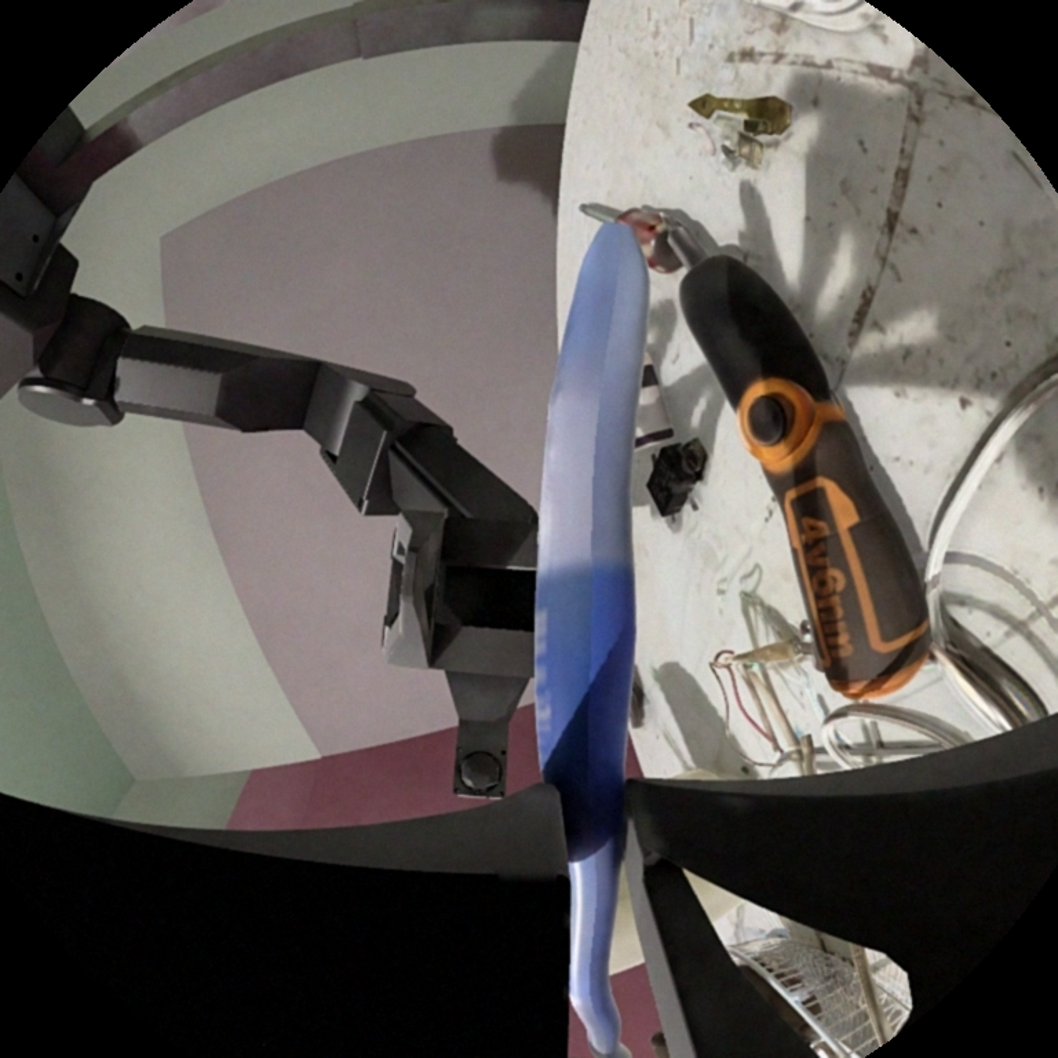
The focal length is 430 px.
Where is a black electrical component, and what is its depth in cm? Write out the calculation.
Position in the image: (666, 489)
Edge pixels: (665, 446), (697, 510)
Size in the image = √((697 − 665)² + (510 − 446)²) = 72 px
Actual size ≈ 4.4 cm
Distance = focal length × actual size ÷ size in the image = 430 × 4.4 ÷ 72 = 26.3 cm
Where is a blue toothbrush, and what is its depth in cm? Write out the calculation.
Position in the image: (584, 681)
Edge pixels: (534, 638), (636, 640)
Size in the image = √((636 − 534)² + (640 − 638)²) = 102 px
Actual size ≈ 1.4 cm
Distance = focal length × actual size ÷ size in the image = 430 × 1.4 ÷ 102 = 5.9 cm
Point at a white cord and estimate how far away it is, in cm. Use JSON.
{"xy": [920, 722], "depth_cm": 7.0}
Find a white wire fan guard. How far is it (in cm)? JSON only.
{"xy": [730, 951], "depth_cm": 19.3}
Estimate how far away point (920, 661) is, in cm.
9.3
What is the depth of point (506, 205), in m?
1.10
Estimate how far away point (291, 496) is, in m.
1.16
